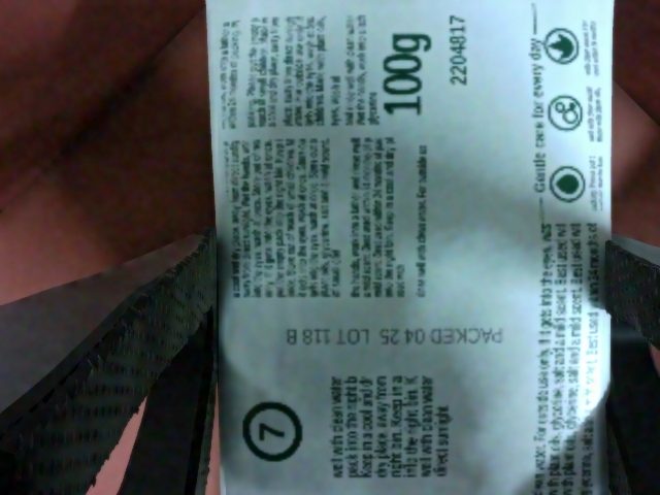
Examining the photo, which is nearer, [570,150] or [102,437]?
[102,437]

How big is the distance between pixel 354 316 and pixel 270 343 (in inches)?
0.45

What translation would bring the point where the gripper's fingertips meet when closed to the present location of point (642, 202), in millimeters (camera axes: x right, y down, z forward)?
(65, -16, 67)

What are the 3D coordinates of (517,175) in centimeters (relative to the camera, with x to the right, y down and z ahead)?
(2.4, -0.9, 9.4)

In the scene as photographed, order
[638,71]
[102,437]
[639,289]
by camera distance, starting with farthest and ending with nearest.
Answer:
1. [638,71]
2. [639,289]
3. [102,437]

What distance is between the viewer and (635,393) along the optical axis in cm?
9.5

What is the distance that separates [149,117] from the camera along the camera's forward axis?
0.174 metres

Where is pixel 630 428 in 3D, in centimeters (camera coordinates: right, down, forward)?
(3.8, 2.3, 9.2)

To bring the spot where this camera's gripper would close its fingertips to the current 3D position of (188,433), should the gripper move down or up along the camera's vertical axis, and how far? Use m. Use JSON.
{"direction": "down", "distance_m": 0.017}

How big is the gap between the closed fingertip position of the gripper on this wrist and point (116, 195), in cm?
9.2

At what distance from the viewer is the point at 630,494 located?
89 mm

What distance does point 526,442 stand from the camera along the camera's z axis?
0.311 feet

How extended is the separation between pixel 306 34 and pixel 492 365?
0.049 metres

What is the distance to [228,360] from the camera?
0.096 meters

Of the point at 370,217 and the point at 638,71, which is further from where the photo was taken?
the point at 638,71

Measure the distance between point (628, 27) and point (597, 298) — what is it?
82 mm

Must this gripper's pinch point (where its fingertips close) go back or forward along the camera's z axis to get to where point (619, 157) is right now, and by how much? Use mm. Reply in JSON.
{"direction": "forward", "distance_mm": 67}

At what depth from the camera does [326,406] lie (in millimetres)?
95

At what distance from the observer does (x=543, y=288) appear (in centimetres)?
9.4

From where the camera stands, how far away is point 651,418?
92 millimetres

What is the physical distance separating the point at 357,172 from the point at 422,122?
0.41 inches

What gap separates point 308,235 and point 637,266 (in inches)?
1.55

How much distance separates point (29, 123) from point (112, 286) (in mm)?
98

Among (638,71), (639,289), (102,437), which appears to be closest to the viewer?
(102,437)

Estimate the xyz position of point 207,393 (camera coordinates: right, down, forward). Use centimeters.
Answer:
(-1.6, 1.9, 9.3)

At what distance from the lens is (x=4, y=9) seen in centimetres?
11.2
